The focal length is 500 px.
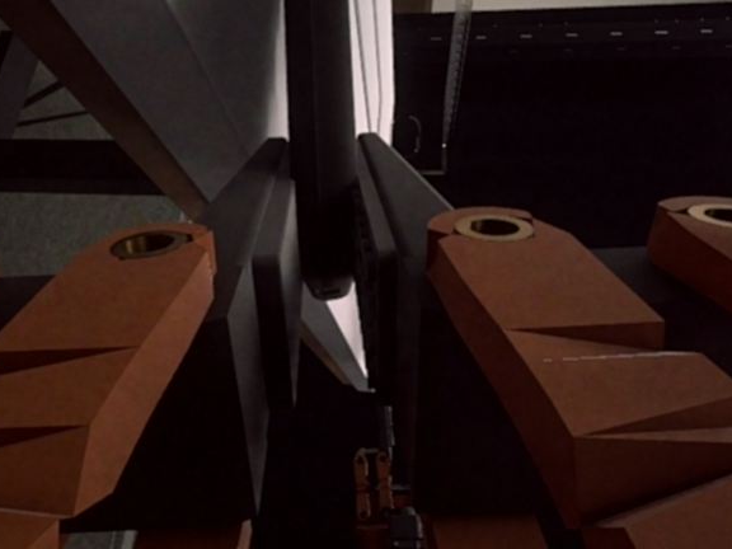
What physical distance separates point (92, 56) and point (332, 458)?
1.66 meters

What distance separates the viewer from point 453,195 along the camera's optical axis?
1849 mm

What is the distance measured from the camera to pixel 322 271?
8.2cm

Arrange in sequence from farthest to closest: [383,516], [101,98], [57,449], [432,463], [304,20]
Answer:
1. [383,516]
2. [101,98]
3. [304,20]
4. [432,463]
5. [57,449]

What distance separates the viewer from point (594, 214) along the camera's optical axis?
1772 mm

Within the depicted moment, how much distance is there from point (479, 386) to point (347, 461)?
5.573 feet

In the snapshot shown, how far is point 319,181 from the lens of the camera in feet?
0.25

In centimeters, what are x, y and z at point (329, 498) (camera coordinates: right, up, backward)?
(-11.6, -70.0, -156.3)

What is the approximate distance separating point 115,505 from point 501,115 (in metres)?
2.03

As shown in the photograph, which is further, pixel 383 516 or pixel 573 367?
pixel 383 516

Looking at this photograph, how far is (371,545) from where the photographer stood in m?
0.40

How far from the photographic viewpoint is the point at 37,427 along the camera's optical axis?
0.067 ft

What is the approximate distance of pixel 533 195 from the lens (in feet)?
5.96

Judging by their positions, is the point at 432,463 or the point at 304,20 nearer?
the point at 432,463

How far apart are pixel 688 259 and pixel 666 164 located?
204.2 cm

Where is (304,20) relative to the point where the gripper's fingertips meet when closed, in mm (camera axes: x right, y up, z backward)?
(-1, 21, 30)

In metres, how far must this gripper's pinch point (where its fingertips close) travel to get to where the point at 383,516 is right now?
0.37

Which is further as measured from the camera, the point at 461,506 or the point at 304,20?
the point at 304,20

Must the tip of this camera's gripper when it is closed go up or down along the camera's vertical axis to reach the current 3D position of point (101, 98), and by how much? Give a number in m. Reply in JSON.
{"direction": "up", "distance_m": 0.026}

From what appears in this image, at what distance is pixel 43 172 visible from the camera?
0.73m

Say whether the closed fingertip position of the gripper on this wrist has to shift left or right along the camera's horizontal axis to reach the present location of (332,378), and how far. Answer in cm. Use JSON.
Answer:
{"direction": "left", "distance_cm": 11.0}

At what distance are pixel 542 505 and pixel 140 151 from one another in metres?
0.14

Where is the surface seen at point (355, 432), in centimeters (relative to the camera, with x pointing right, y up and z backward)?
(-3.9, -52.0, -165.3)

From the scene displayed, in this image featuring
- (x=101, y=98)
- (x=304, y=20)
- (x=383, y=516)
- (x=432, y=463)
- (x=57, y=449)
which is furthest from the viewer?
(x=383, y=516)

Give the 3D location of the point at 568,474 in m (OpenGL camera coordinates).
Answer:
(0.008, -0.008, -0.021)

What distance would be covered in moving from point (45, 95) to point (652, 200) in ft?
5.86

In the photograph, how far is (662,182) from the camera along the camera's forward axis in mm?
1766
